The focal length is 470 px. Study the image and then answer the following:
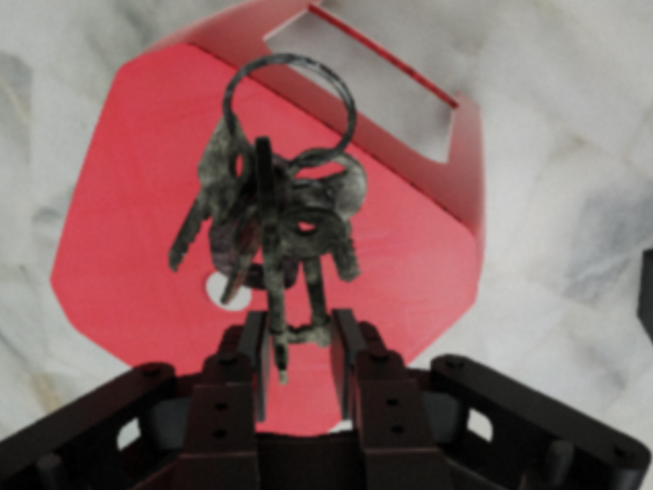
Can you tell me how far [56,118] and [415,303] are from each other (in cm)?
77.5

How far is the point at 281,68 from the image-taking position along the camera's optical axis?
28.8 centimetres

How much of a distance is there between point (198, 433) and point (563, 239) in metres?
0.78

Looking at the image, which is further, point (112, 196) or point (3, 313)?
point (3, 313)

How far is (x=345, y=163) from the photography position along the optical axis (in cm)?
12.4

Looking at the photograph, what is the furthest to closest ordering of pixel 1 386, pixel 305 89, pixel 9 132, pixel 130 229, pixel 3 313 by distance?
pixel 1 386
pixel 3 313
pixel 9 132
pixel 130 229
pixel 305 89

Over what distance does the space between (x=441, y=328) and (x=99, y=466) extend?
26.1cm

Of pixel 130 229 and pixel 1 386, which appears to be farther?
pixel 1 386

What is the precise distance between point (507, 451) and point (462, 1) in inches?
25.62

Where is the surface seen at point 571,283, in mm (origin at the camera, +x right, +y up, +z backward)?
(437, -60, -755)

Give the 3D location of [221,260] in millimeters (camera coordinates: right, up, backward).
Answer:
(-34, -5, -151)

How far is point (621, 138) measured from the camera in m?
0.63

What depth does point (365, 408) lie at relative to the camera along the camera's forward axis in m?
0.08

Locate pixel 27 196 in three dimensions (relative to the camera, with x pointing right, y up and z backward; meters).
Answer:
(-0.630, 0.115, -0.851)

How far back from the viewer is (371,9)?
612 millimetres

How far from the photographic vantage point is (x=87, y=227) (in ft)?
1.04

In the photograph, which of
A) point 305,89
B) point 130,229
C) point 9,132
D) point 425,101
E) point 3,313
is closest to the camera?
point 305,89

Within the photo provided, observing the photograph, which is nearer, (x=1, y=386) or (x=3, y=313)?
(x=3, y=313)

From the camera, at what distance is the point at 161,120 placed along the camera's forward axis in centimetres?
27.0

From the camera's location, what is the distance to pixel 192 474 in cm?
5.8

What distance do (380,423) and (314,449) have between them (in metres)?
0.01

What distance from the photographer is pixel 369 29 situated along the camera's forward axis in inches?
24.68

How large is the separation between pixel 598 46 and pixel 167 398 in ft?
2.39
